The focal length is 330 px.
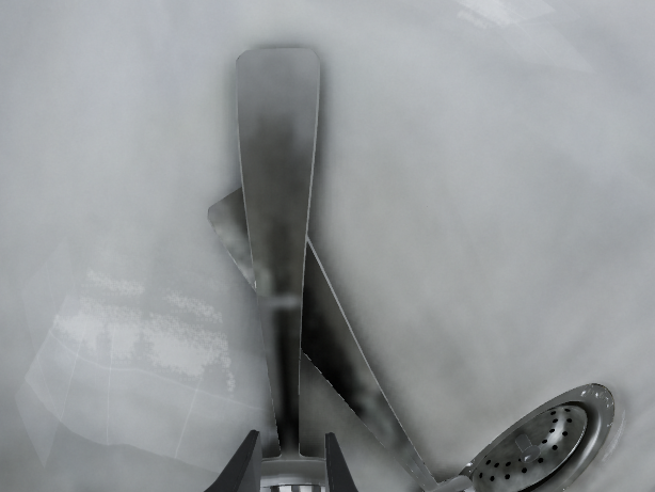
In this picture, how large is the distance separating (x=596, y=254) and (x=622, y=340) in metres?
0.06

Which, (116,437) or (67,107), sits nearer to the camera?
(67,107)

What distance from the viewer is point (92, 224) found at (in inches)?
3.15

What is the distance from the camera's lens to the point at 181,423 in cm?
10.1

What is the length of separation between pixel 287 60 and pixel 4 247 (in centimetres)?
9.5

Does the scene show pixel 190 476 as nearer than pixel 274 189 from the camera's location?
No

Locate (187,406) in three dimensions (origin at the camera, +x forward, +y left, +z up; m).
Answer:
(0.100, 0.048, -0.056)

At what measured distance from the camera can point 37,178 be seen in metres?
0.07

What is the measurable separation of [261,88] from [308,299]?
0.06m

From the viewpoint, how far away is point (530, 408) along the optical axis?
0.11 m

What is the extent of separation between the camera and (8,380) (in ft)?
0.23

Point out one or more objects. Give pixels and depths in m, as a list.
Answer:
- fork (281,224): 0.079 m

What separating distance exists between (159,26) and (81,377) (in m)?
0.12

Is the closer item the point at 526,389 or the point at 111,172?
the point at 111,172

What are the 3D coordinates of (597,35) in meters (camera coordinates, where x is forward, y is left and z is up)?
(0.059, -0.077, 0.057)

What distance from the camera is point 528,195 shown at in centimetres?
8.9

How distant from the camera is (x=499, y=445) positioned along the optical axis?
6.29 inches

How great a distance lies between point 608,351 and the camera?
108 mm
